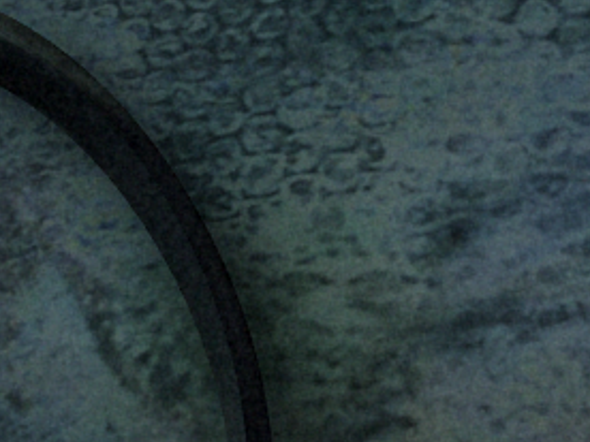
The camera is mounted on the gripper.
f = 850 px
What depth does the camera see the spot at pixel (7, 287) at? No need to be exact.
~9 inches
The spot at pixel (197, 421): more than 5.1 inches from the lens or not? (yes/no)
yes
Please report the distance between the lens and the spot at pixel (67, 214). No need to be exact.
~9 inches
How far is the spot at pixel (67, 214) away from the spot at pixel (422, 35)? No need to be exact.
~4 inches
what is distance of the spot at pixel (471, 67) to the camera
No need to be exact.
~8 inches
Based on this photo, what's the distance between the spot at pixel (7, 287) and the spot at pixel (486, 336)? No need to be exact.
~5 inches
